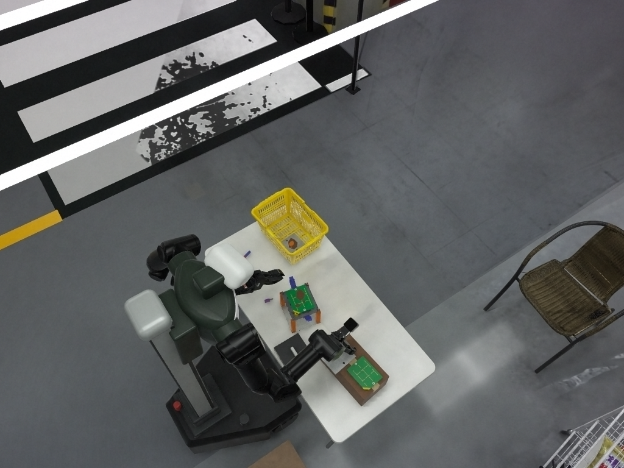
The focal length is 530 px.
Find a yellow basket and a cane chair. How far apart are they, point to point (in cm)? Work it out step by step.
Yellow basket: pixel (289, 192), depth ≈ 282.6 cm
Cane chair: pixel (602, 256), depth ≈ 297.4 cm
Offset across the image ≈ 178.5 cm
Depth offset = 297.4 - 282.6 = 14.8 cm
Straight-line distance = √(offset across the image² + depth offset²) = √(178.5² + 14.8²) = 179.1 cm
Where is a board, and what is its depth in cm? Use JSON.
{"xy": [303, 297], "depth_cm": 250.6}
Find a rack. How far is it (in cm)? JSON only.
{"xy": [590, 456], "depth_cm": 257.3}
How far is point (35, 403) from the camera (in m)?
3.042
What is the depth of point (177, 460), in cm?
288.8
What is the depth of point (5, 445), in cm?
291.8
